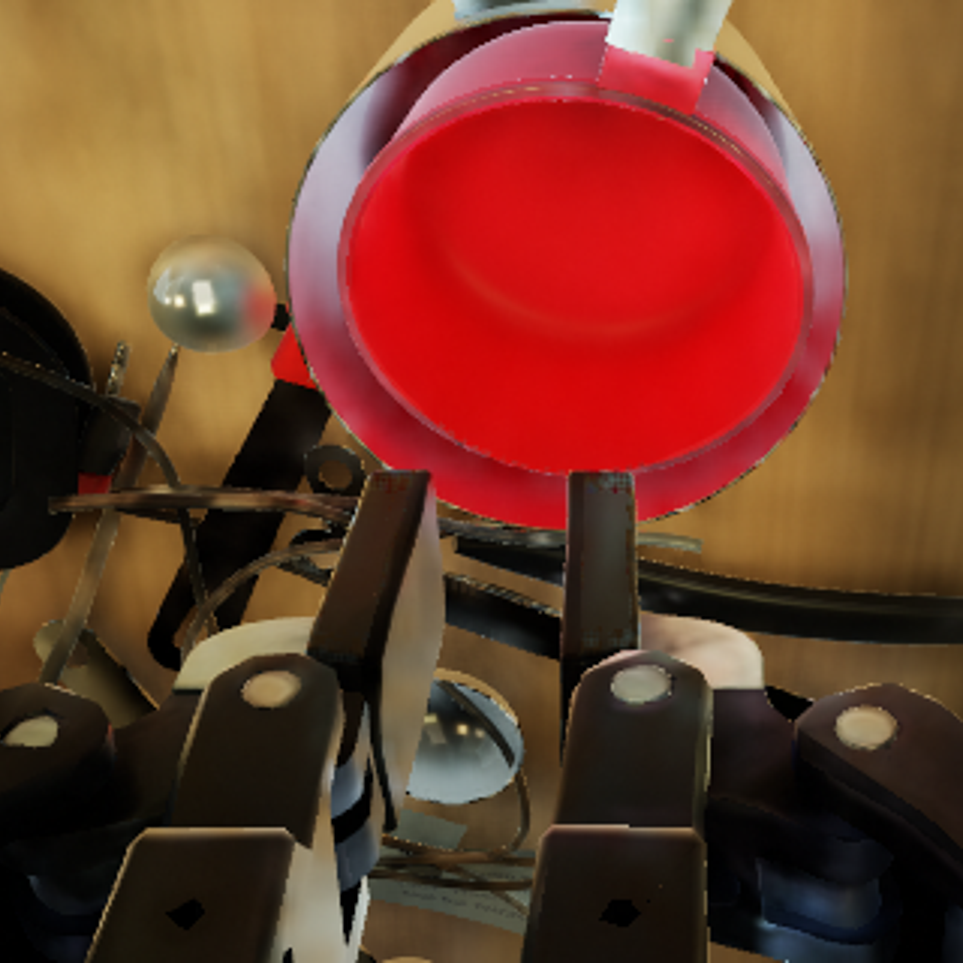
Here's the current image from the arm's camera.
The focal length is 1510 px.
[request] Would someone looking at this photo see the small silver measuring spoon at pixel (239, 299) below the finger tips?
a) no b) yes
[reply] a
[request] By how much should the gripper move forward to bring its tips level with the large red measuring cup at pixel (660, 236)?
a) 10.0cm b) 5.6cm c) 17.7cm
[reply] a
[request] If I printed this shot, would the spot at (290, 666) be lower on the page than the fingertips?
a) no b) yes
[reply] b
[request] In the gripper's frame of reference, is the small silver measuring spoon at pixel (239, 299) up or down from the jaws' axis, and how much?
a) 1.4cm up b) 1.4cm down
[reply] b
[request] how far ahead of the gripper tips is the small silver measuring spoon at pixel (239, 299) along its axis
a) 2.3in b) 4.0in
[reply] b
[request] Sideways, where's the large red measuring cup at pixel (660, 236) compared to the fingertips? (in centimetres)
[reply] 1.9cm right.
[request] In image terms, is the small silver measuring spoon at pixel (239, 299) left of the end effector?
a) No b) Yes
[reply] b
